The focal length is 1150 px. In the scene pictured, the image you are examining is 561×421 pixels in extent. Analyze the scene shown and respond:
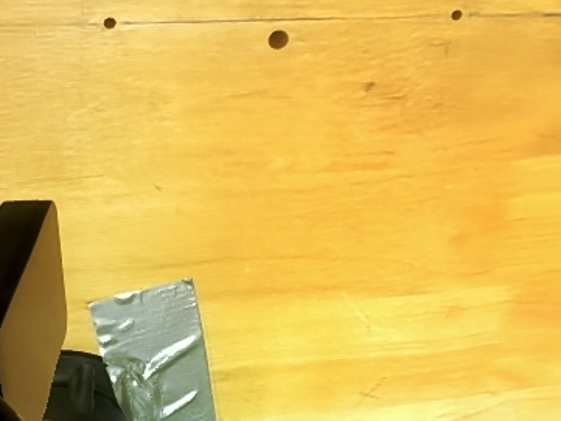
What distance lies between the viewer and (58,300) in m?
0.160

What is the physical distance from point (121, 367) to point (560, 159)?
0.752 feet

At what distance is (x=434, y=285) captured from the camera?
571 millimetres

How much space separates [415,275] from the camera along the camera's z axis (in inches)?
22.21

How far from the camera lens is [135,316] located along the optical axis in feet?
1.744

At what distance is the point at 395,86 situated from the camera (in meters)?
0.496

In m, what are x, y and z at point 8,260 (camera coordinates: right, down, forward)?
(-0.033, 0.006, 0.141)

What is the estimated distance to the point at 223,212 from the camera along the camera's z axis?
0.511 meters

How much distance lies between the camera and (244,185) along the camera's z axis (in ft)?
1.658

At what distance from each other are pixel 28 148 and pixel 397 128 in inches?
6.29

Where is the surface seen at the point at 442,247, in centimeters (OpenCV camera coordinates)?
(7.9, 1.8, 55.8)

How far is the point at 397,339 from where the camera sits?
1.924ft

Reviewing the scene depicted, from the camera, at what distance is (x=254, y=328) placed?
0.556 m

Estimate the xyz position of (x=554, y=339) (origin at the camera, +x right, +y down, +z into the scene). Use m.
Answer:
(0.147, 0.069, 0.619)

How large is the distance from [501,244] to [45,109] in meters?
0.237

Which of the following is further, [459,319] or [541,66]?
[459,319]

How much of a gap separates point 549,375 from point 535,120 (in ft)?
0.566

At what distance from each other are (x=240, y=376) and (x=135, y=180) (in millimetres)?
132

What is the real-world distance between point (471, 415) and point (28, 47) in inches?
13.05
